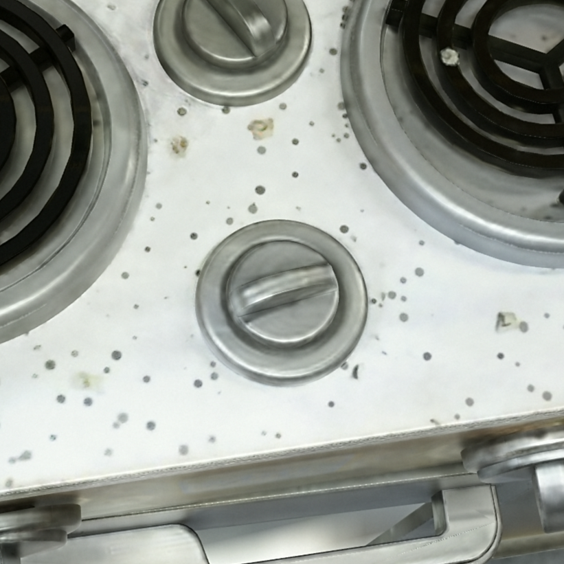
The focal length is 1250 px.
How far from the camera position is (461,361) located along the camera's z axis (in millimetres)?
391

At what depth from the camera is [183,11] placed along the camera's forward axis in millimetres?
408

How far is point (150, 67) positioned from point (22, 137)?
5.0 cm

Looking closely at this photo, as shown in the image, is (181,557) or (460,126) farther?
(181,557)

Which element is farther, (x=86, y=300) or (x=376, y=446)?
(x=376, y=446)

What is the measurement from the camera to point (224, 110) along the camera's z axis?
41.0cm

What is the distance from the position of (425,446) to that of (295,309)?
0.09 meters

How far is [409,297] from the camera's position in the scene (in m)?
0.40

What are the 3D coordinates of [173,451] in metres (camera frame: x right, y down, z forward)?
(-0.032, 0.050, 0.372)

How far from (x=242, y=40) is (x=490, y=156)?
0.289ft

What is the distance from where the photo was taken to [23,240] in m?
0.37

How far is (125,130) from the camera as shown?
39.1 cm

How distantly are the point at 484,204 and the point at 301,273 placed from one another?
67mm

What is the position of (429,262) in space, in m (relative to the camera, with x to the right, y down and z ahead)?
(0.047, -0.006, 0.401)

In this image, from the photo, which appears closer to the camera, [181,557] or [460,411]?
[460,411]

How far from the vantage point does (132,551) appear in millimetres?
488

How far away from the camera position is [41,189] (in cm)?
38.7
